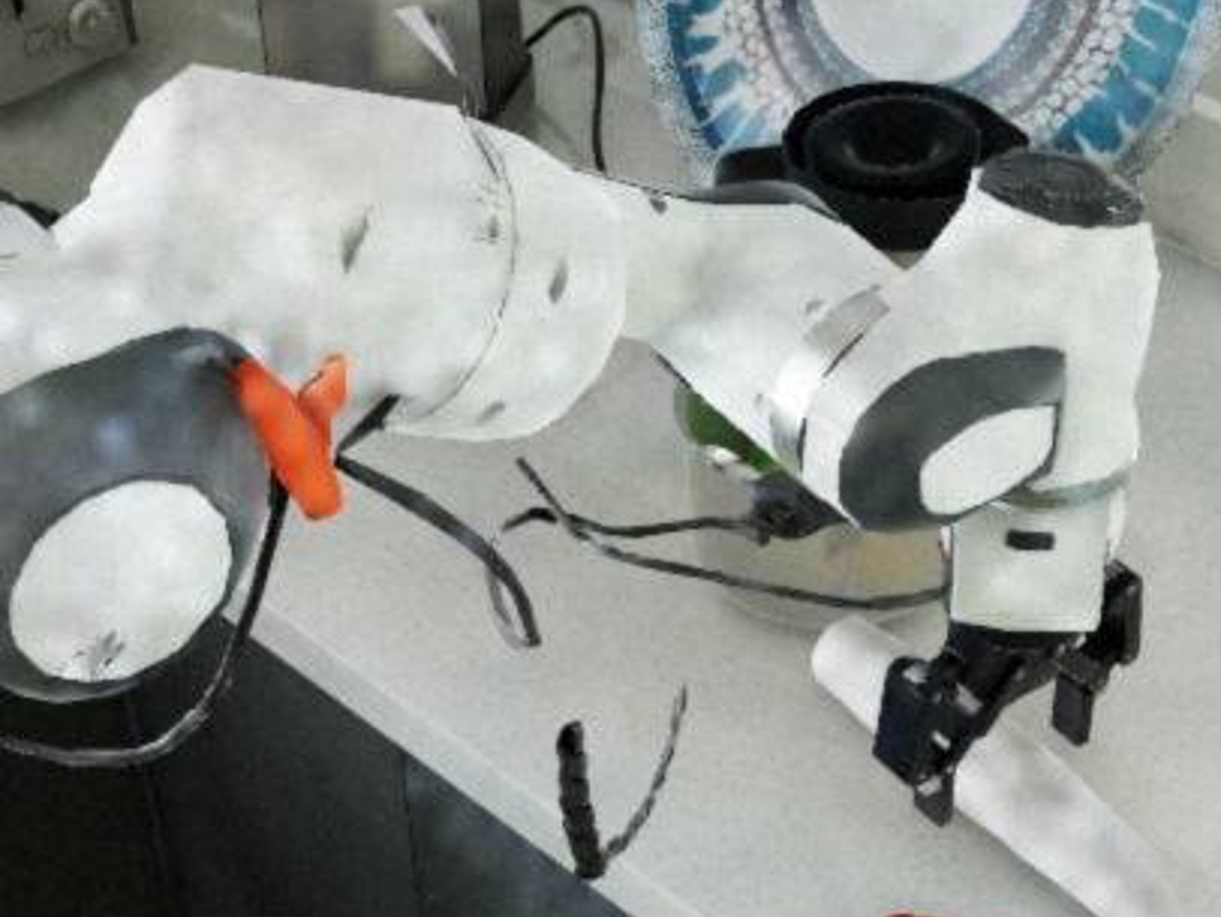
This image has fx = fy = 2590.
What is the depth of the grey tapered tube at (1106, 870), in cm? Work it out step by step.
Real size ≈ 4.3 cm
Opposite edges: (1080, 901), (1137, 836)
Apparent size = √((1137 − 1080)² + (901 − 836)²) = 86 px
Depth = focal length × real size / apparent size = 2590 × 4.3 / 86 = 129.5 cm
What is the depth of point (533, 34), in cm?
184.1
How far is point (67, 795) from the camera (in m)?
1.686
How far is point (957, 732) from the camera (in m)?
1.218
